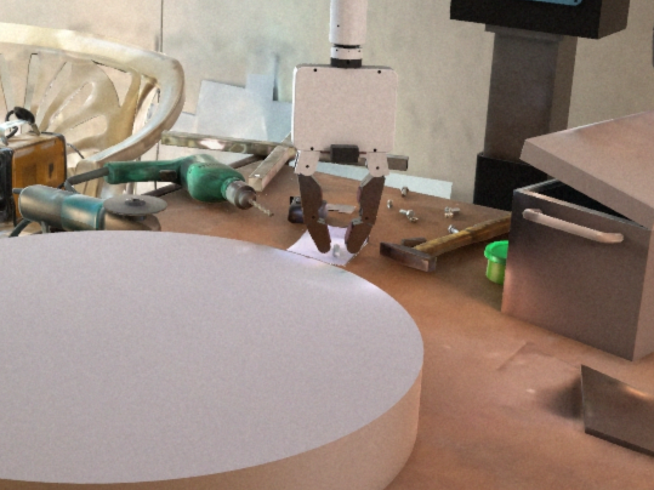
Q: Distance to the point at (24, 52) exceeds distance to the yellow handled hammer located at (426, 252) by how much? (in feet) Answer in JSON.
A: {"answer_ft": 4.6}
Q: At what distance from the camera does the grey metal toolbox located at (609, 275) appear? (in feet) Answer in JSON.
A: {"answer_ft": 5.3}
Q: What's the depth to the point at (327, 188)? (in feet) Answer in JSON.
A: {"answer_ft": 7.6}
